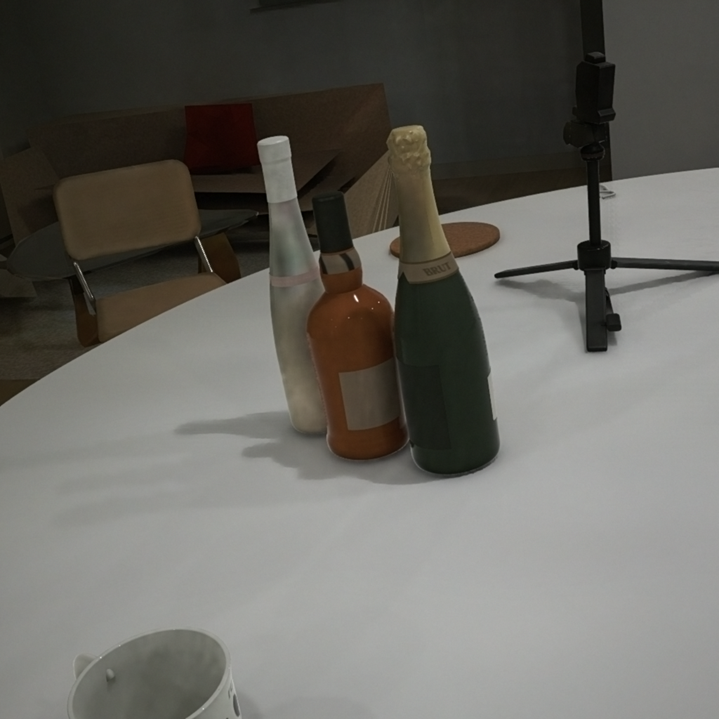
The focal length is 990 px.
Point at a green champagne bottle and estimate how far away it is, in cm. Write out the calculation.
Location: (450, 314)
Endpoints: (405, 126), (461, 473)
Size in pixels = √((461 - 405)² + (473 - 126)²) = 351 px
Actual size ≈ 31.6 cm
Depth = focal length × actual size / size in pixels = 990 × 31.6 / 351 = 89.1 cm
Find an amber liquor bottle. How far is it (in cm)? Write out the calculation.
Location: (370, 373)
Endpoints: (334, 191), (366, 459)
Size in pixels = √((366 - 334)² + (459 - 191)²) = 270 px
Actual size ≈ 26.1 cm
Depth = focal length × actual size / size in pixels = 990 × 26.1 / 270 = 95.7 cm
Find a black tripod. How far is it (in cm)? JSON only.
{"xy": [594, 66], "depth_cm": 114.3}
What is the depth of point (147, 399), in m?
1.20
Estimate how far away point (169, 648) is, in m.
0.62
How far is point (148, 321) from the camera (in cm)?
148.7
